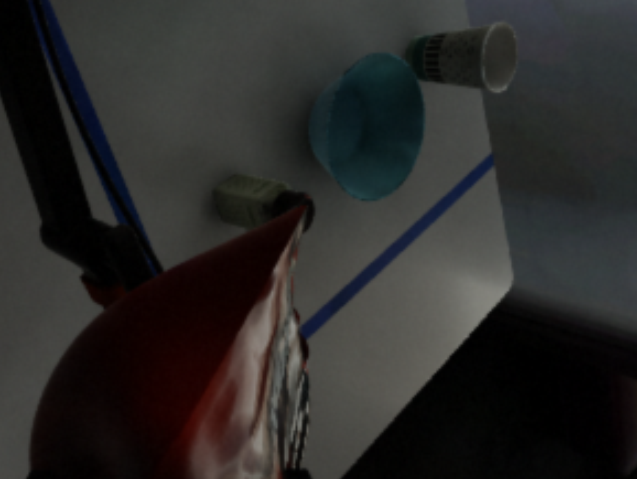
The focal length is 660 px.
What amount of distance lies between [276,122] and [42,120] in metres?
0.49

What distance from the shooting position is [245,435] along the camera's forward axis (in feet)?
0.56

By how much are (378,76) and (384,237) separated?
237 millimetres

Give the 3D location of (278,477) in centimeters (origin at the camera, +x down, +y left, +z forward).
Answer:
(6.9, 1.3, 20.4)

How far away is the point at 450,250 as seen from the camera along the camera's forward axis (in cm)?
108.8

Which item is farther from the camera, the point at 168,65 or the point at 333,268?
the point at 333,268

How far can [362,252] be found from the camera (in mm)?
929

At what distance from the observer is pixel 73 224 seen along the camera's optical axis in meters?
0.31

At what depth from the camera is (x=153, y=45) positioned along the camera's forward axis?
616 millimetres

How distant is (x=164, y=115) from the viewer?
644 millimetres

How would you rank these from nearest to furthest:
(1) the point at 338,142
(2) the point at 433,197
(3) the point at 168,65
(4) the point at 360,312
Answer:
(3) the point at 168,65
(1) the point at 338,142
(4) the point at 360,312
(2) the point at 433,197

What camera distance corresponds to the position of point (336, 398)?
95.0 centimetres

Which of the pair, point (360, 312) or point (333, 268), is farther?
point (360, 312)

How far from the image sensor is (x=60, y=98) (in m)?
0.56

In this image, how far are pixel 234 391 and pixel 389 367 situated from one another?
2.905 ft

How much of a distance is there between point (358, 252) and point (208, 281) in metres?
0.75

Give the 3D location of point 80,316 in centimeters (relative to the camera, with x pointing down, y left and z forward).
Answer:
(7.6, 23.0, 62.2)
